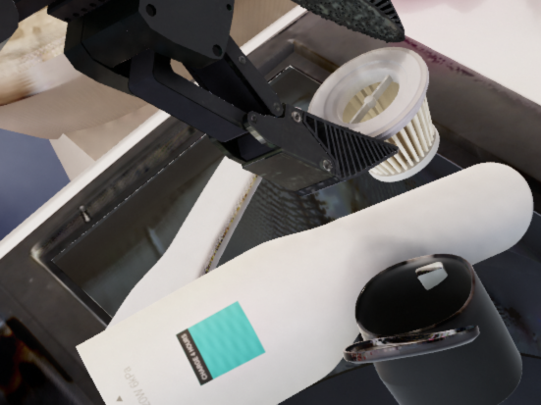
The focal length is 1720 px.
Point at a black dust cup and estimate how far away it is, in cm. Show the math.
Pixel: (441, 308)
Opposite edges: (359, 329), (506, 329)
Size in pixels = 506 - 359 = 147 px
Actual size ~ 7.2 cm
Distance = focal length * actual size / size in pixels = 1720 * 7.2 / 147 = 84.2 cm
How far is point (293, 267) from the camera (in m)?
0.863
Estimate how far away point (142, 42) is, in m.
0.704
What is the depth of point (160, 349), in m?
0.852
